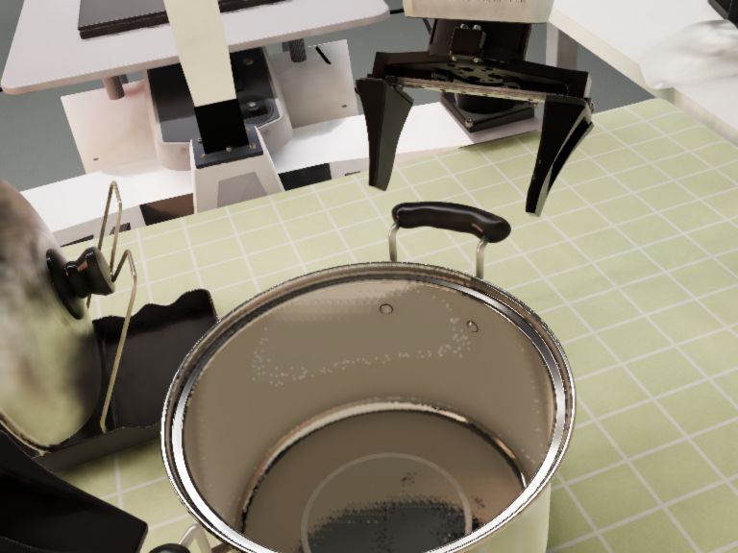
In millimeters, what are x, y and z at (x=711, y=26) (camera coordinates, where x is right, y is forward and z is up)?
(466, 1064, 341)

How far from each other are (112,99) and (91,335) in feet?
2.487

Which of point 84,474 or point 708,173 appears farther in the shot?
point 708,173

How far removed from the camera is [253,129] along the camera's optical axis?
937 mm

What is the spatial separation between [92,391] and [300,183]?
20.28 inches

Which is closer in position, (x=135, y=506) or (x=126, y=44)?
(x=135, y=506)

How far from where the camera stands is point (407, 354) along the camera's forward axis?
21.71 inches

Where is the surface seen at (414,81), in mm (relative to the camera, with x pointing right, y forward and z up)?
(31, 531, 133)

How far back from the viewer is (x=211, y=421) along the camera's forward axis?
479 mm

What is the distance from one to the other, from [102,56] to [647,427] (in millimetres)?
835

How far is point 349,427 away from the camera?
1.878ft

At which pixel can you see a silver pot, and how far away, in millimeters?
(338, 387), 569 millimeters

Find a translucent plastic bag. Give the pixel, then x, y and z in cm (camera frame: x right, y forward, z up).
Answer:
[694, 61], at (40.8, 98.1, 27.0)

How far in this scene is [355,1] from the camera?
1098 millimetres

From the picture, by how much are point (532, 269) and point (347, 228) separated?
19.1 cm

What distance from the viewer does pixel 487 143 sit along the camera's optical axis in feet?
2.885

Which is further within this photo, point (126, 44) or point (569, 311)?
point (126, 44)

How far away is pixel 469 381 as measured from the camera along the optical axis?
0.540 metres

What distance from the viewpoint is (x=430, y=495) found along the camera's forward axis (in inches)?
20.41
